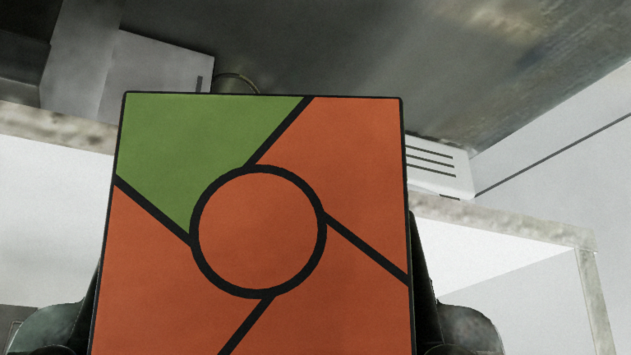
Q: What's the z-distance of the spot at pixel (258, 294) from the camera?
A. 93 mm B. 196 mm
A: A
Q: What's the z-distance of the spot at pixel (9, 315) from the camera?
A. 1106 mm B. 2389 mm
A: A
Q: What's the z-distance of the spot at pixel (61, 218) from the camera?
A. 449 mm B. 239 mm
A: B
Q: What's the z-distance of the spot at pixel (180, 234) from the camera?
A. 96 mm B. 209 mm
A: A
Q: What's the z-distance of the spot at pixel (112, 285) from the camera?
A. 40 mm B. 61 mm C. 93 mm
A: C
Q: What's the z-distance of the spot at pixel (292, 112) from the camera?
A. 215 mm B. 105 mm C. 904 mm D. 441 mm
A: B
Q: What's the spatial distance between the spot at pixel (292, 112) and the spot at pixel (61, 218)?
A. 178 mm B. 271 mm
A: A
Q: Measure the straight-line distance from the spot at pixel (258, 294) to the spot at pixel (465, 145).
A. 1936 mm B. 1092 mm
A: B
